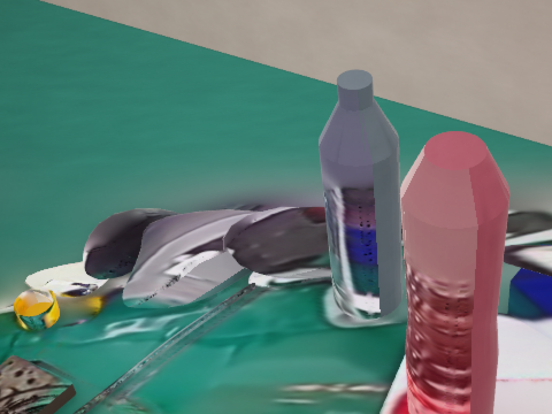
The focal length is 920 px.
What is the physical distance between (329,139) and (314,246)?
0.180 metres

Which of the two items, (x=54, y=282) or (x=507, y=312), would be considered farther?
(x=54, y=282)

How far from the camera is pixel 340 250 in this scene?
803mm

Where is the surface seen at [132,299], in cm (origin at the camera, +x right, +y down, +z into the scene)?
(-13.5, 8.7, 87.6)

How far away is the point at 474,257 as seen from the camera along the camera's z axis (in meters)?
0.600

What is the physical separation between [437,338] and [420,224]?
0.358ft

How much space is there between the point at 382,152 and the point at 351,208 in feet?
0.193

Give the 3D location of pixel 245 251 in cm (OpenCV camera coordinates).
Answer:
(-2.9, 4.3, 89.4)

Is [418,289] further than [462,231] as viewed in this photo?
Yes

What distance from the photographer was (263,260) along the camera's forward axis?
0.887 meters

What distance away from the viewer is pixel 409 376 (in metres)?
0.718

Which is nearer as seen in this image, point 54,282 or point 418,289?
point 418,289

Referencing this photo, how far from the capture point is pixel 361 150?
0.727 meters

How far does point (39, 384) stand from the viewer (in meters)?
0.828

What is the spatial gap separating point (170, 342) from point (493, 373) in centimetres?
30.8

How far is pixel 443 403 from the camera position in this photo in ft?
2.308

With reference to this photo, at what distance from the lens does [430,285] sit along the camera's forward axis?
626 millimetres

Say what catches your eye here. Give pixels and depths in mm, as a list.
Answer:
- grey-blue bottle (352, 191): 749 mm
- brown soldering iron stand (48, 391): 821 mm
- red bottle (438, 224): 584 mm
